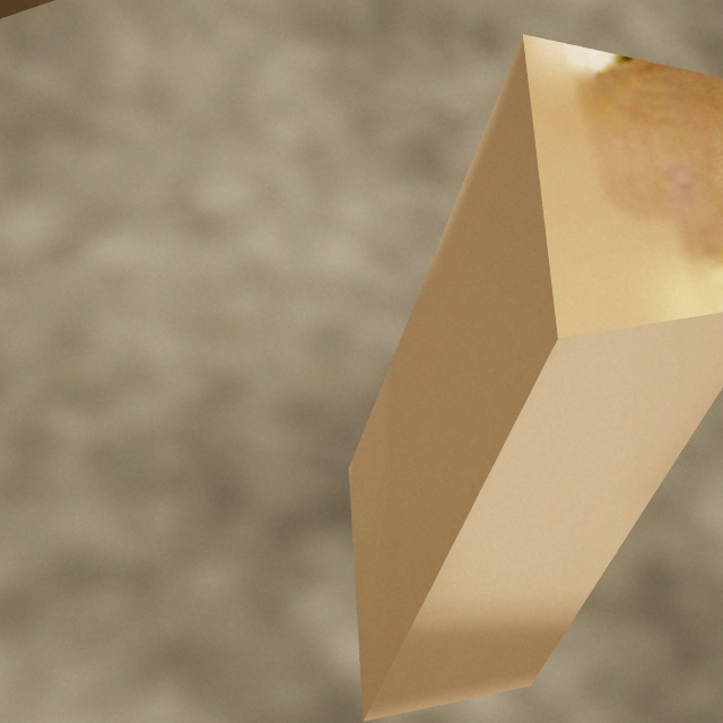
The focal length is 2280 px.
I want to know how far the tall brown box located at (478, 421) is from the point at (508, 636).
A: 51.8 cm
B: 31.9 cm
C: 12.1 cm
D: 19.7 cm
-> D
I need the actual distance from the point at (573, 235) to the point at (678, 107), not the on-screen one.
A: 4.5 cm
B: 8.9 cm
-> B
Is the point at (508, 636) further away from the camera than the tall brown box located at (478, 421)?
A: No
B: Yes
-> B
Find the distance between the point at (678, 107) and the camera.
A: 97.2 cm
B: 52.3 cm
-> A
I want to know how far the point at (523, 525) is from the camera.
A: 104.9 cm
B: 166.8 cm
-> A
